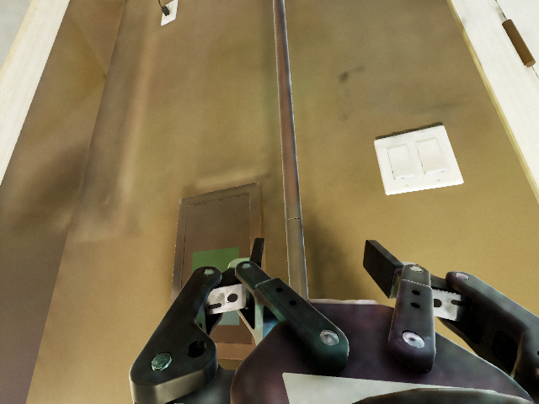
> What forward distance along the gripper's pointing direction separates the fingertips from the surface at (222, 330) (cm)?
18.1
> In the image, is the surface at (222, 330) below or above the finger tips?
below
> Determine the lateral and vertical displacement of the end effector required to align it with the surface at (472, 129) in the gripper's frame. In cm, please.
right 30.8, up 10.1
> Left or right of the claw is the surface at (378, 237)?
right
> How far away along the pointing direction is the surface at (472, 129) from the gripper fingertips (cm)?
24.6
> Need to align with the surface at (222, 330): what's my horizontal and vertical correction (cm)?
left 12.4, down 26.1
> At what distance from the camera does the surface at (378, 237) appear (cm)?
37.9
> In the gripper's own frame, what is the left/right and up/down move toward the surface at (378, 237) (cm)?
right 15.2, down 8.0
